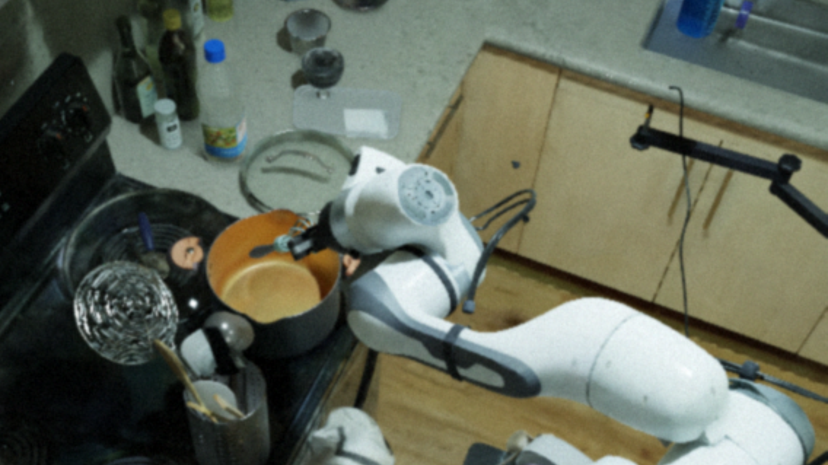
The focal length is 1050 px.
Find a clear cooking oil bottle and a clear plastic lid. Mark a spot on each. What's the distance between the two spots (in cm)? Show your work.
Clear cooking oil bottle: pixel (222, 147), depth ≈ 206.5 cm
Clear plastic lid: pixel (350, 105), depth ≈ 221.4 cm
Offset in the image plane ≈ 27.5 cm
Depth offset = 221.4 − 206.5 = 14.9 cm
Distance = √(offset in the image plane² + depth offset²) = √(27.5² + 14.9²) = 31.3 cm
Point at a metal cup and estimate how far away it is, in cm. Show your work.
Pixel: (305, 38)
Edges: (290, 37), (330, 23)
Apparent size = √((330 − 290)² + (37 − 23)²) = 42 px
Real size ≈ 9.5 cm
Depth = focal length × real size ÷ apparent size = 1050 × 9.5 ÷ 42 = 237.5 cm
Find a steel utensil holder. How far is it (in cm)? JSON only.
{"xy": [216, 442], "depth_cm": 156.0}
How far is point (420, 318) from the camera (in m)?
1.144
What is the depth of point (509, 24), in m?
2.382
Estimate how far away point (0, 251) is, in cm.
171.6
